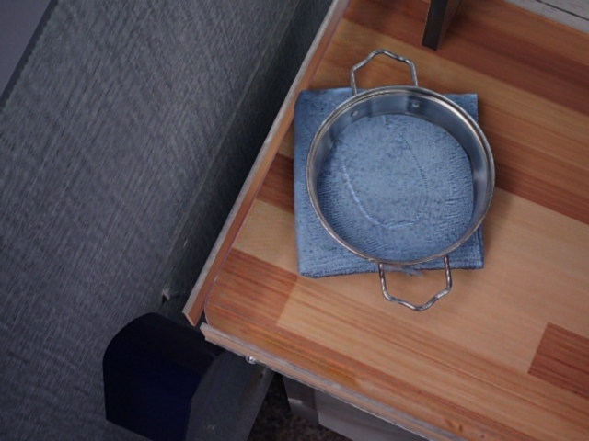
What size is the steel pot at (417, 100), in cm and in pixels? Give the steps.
Actual size ≈ 9.9 cm
Edge pixels: (315, 133), (480, 225)
Size in pixels = √((480 - 315)² + (225 - 133)²) = 189 px
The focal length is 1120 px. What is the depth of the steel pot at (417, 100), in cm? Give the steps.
Distance = focal length × actual size / size in pixels = 1120 × 9.9 / 189 = 58.7 cm
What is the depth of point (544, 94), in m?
0.631
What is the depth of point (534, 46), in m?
0.638
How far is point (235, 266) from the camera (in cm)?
60.9
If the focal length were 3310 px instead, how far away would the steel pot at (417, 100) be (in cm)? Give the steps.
Distance = focal length × actual size / size in pixels = 3310 × 9.9 / 189 = 173.4 cm
